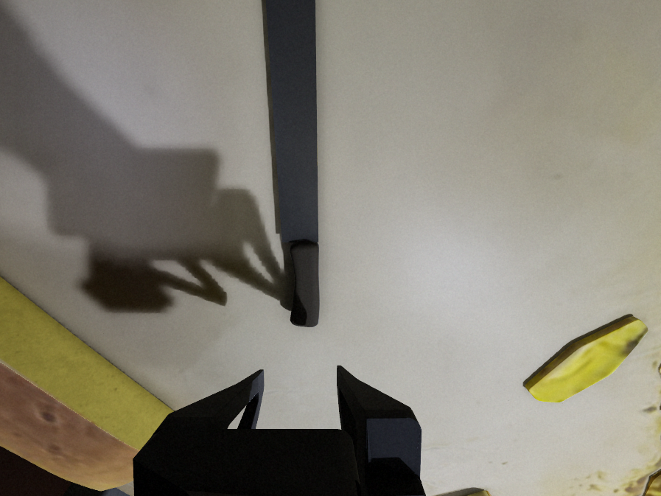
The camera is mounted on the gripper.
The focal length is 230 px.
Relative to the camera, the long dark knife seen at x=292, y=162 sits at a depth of 14.7 centimeters.
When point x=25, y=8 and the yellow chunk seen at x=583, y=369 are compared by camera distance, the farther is the yellow chunk seen at x=583, y=369.
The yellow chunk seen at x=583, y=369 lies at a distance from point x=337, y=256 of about 25.1 centimeters.
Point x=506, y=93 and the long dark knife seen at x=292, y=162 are 13.9 centimeters apart.
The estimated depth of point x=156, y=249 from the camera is 17.2 centimeters.
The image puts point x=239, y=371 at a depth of 22.5 centimeters.
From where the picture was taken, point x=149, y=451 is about 7.3 centimeters away.
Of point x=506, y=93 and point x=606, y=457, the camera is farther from point x=606, y=457.
